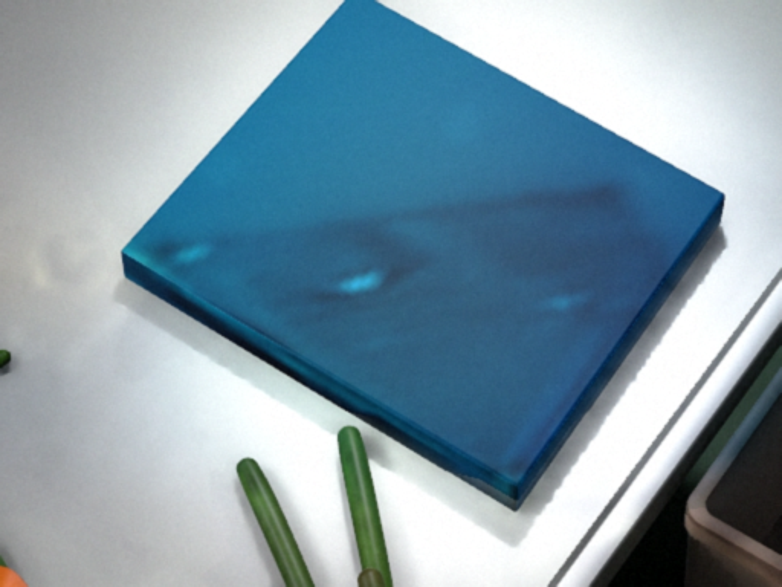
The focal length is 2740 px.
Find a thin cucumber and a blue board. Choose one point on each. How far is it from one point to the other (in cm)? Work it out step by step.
Thin cucumber: at (368, 538), depth ≈ 219.9 cm
Blue board: at (407, 162), depth ≈ 238.6 cm
Gap in the image plane ≈ 31.2 cm
Depth gap = 238.6 - 219.9 = 18.7 cm
Total distance = √(gap in the image plane² + depth gap²) = √(31.2² + 18.7²) = 36.4 cm
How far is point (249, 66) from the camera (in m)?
2.494
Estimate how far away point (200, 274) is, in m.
2.322
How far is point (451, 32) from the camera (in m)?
2.516
